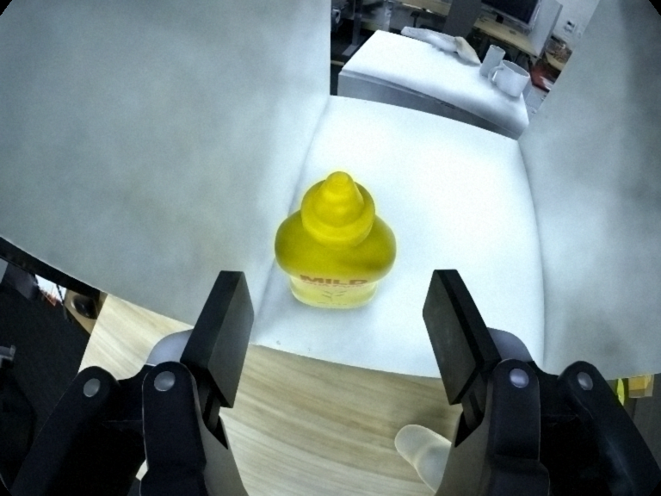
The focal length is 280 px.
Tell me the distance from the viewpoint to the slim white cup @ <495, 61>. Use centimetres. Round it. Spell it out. fifty-five centimetres
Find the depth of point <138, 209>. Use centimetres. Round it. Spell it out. nine centimetres
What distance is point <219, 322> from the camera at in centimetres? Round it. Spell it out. six centimetres
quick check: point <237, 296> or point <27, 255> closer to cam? point <237, 296>
